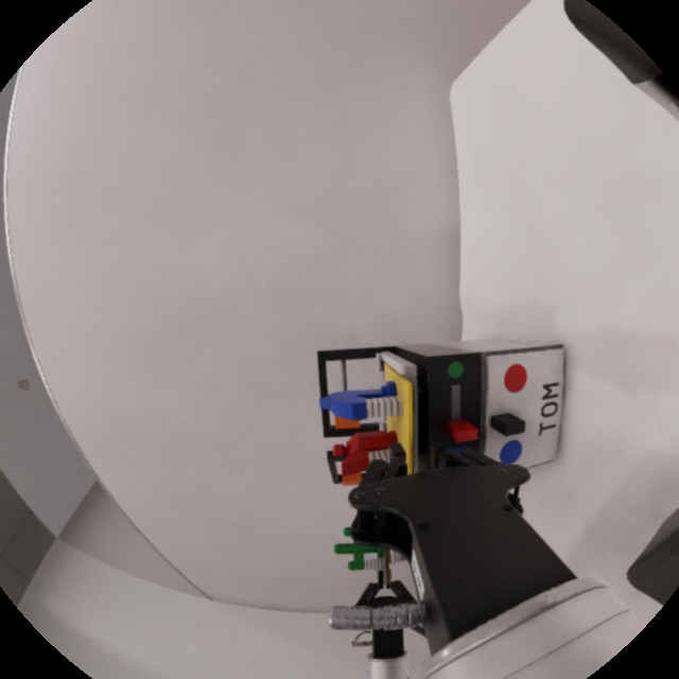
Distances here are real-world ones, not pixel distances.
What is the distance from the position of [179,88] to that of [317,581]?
1.705m

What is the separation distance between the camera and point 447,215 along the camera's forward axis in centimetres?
45.1

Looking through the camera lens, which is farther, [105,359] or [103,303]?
[105,359]

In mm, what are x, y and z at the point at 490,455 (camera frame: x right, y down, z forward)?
(139, 106, 226)

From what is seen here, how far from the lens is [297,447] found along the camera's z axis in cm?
64.0

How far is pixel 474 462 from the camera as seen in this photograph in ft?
0.455

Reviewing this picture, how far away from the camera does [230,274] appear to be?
49.1 cm

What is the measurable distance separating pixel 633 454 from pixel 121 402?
0.942m

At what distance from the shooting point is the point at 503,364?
0.732 ft

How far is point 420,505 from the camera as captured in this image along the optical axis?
0.102 meters

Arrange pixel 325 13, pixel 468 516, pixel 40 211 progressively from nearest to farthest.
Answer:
pixel 468 516 < pixel 325 13 < pixel 40 211

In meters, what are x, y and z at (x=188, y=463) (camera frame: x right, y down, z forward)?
(-0.419, 0.343, 0.677)

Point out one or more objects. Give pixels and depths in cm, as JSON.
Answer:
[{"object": "teapot", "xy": [362, 444], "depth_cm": 24.7}, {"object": "knight", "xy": [354, 402], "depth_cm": 22.4}, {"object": "cactus", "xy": [342, 549], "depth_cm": 33.4}, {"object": "support", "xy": [392, 406], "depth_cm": 22.1}]

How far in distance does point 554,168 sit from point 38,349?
1.220m

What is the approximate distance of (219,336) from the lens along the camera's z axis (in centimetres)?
53.6

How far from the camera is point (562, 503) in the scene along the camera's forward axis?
0.202 m

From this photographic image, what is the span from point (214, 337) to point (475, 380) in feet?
1.572

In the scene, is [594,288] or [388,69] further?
[388,69]
